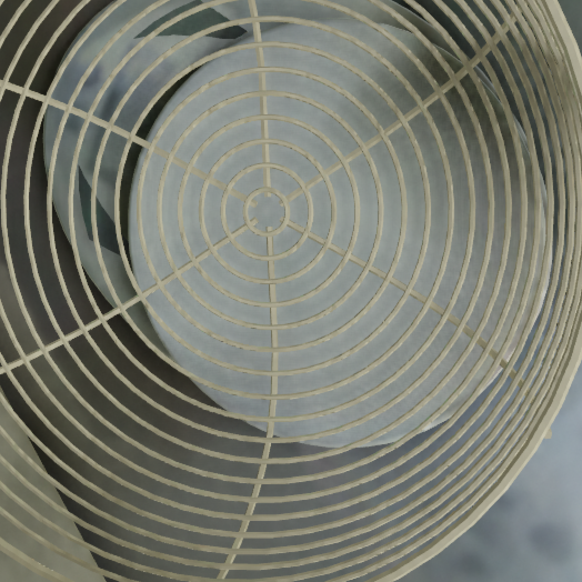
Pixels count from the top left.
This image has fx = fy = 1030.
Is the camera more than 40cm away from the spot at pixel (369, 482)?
No
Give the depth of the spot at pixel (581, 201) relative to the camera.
19.8cm
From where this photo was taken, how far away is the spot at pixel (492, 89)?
26.7cm
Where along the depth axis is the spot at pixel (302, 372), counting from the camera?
26.2cm
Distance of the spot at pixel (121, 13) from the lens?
29.0cm
